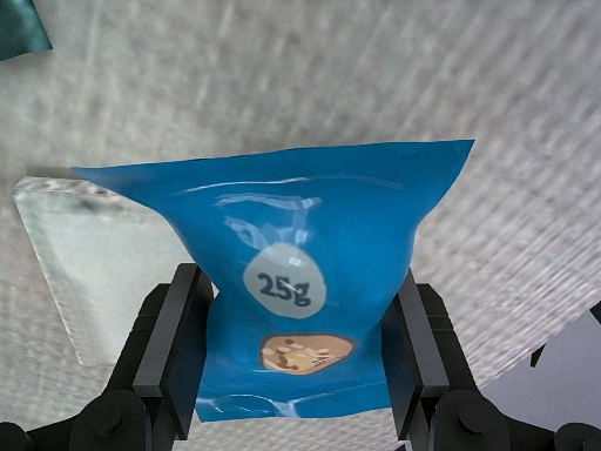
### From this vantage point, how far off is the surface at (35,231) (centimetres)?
Looks like 13.9 cm.

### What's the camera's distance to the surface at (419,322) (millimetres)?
86 mm or so.

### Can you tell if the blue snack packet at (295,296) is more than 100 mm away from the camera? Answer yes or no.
no

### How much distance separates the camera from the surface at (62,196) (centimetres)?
13.0 cm, roughly.

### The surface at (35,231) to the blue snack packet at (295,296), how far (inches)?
The distance is about 4.4 in.

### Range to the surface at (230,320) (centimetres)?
9.4 cm.

